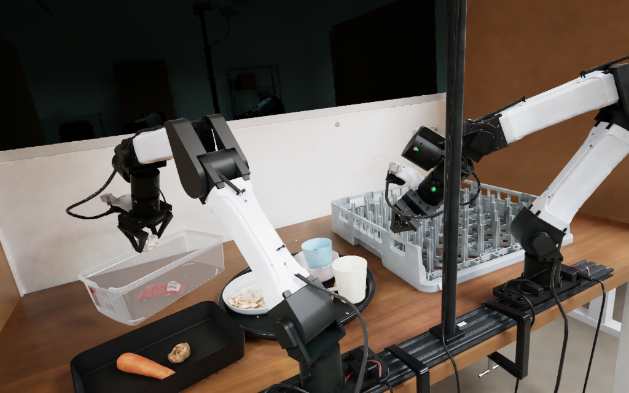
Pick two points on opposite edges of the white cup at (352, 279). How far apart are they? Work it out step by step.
Physical span: about 6.5 cm
Endpoints: (335, 279), (365, 279)
Span in the image = 365 - 335 = 30 px
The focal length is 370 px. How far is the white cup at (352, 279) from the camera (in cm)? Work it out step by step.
Depth = focal length * physical span / span in the image = 370 * 6.5 / 30 = 80.2 cm
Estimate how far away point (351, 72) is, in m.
1.378
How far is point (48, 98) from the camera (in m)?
1.003
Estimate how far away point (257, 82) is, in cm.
123.5
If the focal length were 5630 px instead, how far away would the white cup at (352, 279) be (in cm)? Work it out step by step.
Depth = focal length * physical span / span in the image = 5630 * 6.5 / 30 = 1219.8 cm
